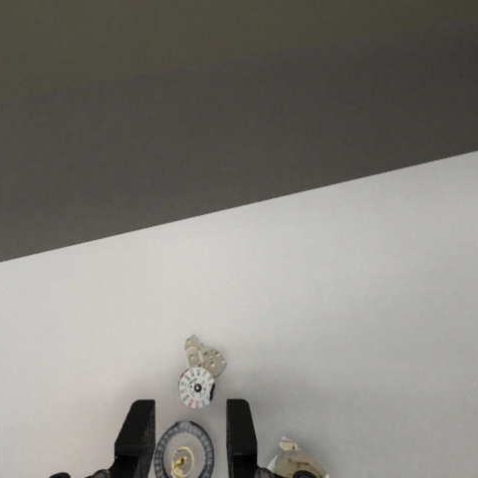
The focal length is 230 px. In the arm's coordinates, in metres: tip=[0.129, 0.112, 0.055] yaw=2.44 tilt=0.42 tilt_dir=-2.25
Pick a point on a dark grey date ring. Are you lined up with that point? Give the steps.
Dark grey date ring: at (207, 469)
Spot straight below the gripper: (195, 406)
Error right in the image ≈ 0.006 m
Error up in the image ≈ -0.021 m
Image right, in the arm's axes = (cos(yaw), sin(yaw)) = (cos(2.44), sin(2.44)) = (-0.764, 0.645)
Image up, in the arm's axes = (-sin(yaw), cos(yaw)) = (-0.645, -0.764)
Move = error right * image right + error up * image up = 0.006 * (-0.764, 0.645) + (-0.021) * (-0.645, -0.764) = (0.009, 0.020) m
Goal = tip + move = (0.129, 0.112) + (0.009, 0.020) = (0.138, 0.132) m
Distance to move = sqrt(0.009^2 + 0.020^2) = 0.022 m
Lined up (within 0.02 m)? 0.022 >= 0.02, so no
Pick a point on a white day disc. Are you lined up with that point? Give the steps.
White day disc: at (193, 382)
Spot straight below the gripper: (195, 406)
Error right in the image ≈ -0.001 m
Error up in the image ≈ 0.010 m
Image right, in the arm's axes = (cos(yaw), sin(yaw)) = (cos(2.44), sin(2.44)) = (-0.764, 0.645)
Image up, in the arm's axes = (-sin(yaw), cos(yaw)) = (-0.645, -0.764)
Move = error right * image right + error up * image up = -0.001 * (-0.764, 0.645) + 0.010 * (-0.645, -0.764) = (-0.006, -0.008) m
Goal = tip + move = (0.129, 0.112) + (-0.006, -0.008) = (0.123, 0.104) m
Distance to move = sqrt((-0.006)^2 + (-0.008)^2) = 0.010 m
Lined up (within 0.02 m)? 0.010 < 0.02, so yes
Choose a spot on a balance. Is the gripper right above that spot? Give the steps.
Balance: at (175, 473)
Spot straight below the gripper: (195, 406)
Error right in the image ≈ -0.007 m
Error up in the image ≈ -0.021 m
Image right, in the arm's axes = (cos(yaw), sin(yaw)) = (cos(2.44), sin(2.44)) = (-0.764, 0.645)
Image up, in the arm's axes = (-sin(yaw), cos(yaw)) = (-0.645, -0.764)
Move = error right * image right + error up * image up = -0.007 * (-0.764, 0.645) + (-0.021) * (-0.645, -0.764) = (0.019, 0.012) m
Goal = tip + move = (0.129, 0.112) + (0.019, 0.012) = (0.148, 0.124) m
Distance to move = sqrt(0.019^2 + 0.012^2) = 0.022 m
Lined up (within 0.02 m)? 0.022 >= 0.02, so no
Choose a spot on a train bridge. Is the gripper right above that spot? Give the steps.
Train bridge: at (215, 367)
Spot straight below the gripper: (195, 406)
Error right in the image ≈ 0.010 m
Error up in the image ≈ 0.016 m
Image right, in the arm's axes = (cos(yaw), sin(yaw)) = (cos(2.44), sin(2.44)) = (-0.764, 0.645)
Image up, in the arm's axes = (-sin(yaw), cos(yaw)) = (-0.645, -0.764)
Move = error right * image right + error up * image up = 0.010 * (-0.764, 0.645) + 0.016 * (-0.645, -0.764) = (-0.018, -0.006) m
Goal = tip + move = (0.129, 0.112) + (-0.018, -0.006) = (0.111, 0.106) m
Distance to move = sqrt((-0.018)^2 + (-0.006)^2) = 0.019 m
Lined up (within 0.02 m)? 0.019 < 0.02, so yes
